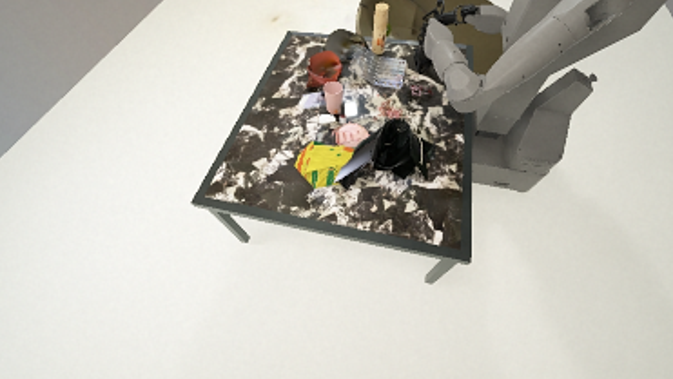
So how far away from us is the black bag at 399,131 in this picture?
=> The distance between the lens and the black bag at 399,131 is 1.20 m.
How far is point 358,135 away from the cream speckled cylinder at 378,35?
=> As the crow flies, point 358,135 to the cream speckled cylinder at 378,35 is 0.57 m.
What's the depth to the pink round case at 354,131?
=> The depth of the pink round case at 354,131 is 1.25 m.
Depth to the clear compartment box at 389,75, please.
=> The clear compartment box at 389,75 is at a depth of 1.39 m.
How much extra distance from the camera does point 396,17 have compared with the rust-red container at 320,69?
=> The depth of point 396,17 exceeds that of the rust-red container at 320,69 by 0.93 m.
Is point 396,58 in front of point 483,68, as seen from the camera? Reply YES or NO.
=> YES
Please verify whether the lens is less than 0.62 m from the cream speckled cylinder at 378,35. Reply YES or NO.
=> NO
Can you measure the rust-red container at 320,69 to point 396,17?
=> The vector from the rust-red container at 320,69 to point 396,17 has a length of 1.40 m.
